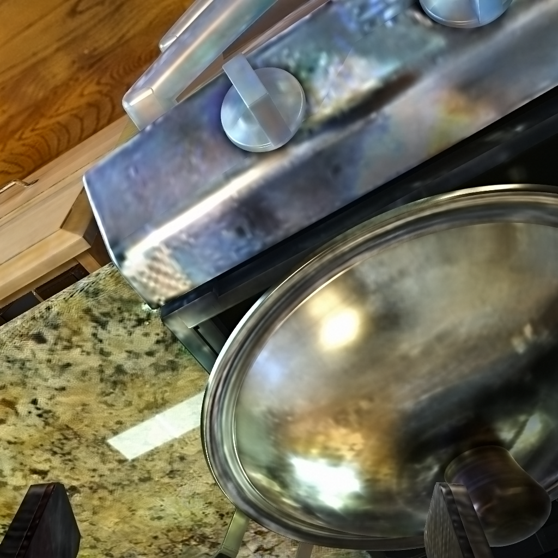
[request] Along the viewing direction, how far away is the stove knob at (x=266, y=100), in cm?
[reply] approximately 25 centimeters
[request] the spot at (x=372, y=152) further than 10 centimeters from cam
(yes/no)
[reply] yes
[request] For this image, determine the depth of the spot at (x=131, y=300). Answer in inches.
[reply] approximately 13 inches
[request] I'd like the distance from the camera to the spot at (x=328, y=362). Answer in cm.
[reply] approximately 22 centimeters
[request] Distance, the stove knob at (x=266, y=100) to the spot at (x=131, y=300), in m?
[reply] approximately 0.16 meters
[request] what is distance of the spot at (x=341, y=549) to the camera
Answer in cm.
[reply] approximately 54 centimeters
